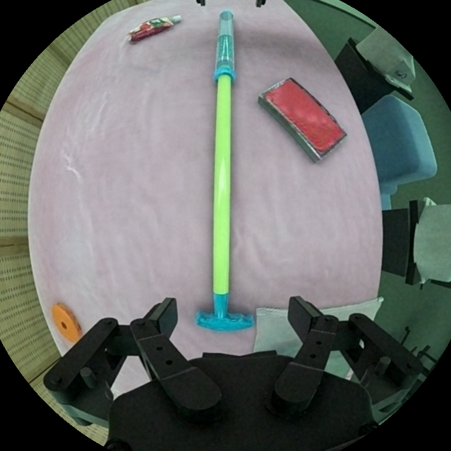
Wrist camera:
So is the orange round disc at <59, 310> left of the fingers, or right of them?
Pretty sure it's left.

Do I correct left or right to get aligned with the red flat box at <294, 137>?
It's right for the red flat box at <294, 137>.

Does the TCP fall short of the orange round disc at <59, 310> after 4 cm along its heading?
Yes

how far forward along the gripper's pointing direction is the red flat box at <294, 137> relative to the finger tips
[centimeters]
It's 7.7 cm.

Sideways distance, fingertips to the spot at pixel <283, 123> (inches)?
Approximately 2.8 in to the right.

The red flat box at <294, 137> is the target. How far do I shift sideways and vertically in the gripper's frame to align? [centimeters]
Move the gripper 8.7 cm to the right and 18.2 cm up.

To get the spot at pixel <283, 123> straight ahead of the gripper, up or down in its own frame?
In the gripper's own frame, the vertical direction toward the spot at pixel <283, 123> is up.

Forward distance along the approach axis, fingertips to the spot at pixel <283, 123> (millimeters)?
Still 71 mm.

